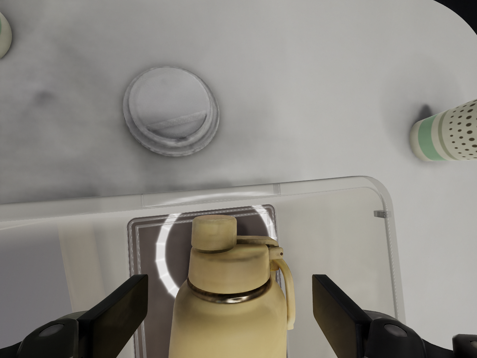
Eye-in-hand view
forward distance from the fingertips along the gripper's pointing direction to the white cup lid - 5.7 cm
gripper translation to the point at (219,250) - 0.9 cm to the left, 1.0 cm up, 2.3 cm forward
planar TCP move to the white cup lid - 5.7 cm to the left, 12.5 cm up
gripper proximity winner the point at (245,23) vs the point at (261,268) - the point at (261,268)
